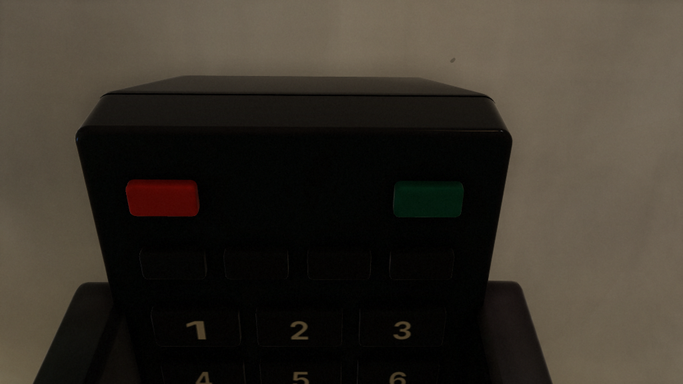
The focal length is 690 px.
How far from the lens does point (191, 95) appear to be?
0.08 metres

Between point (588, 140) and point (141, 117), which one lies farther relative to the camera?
point (588, 140)

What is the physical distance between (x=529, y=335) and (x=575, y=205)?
0.07m

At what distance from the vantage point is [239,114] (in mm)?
72

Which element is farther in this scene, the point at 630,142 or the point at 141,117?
the point at 630,142

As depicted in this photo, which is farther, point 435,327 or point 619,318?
point 619,318

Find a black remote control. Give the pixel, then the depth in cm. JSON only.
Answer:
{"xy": [259, 237], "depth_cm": 7.7}

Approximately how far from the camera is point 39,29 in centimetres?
12.4

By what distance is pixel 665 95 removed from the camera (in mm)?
134

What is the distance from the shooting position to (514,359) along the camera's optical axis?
0.08 meters

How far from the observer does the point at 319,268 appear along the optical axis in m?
0.08

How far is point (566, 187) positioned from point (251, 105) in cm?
9.2

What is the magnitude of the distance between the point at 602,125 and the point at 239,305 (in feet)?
0.29

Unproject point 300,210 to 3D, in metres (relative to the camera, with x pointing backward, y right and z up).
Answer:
(-0.075, -0.004, -0.002)

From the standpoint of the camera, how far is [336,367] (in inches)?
3.45

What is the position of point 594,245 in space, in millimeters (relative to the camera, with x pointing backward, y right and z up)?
(-155, 57, -12)

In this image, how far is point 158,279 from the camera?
81mm

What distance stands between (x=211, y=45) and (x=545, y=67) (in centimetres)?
6.2
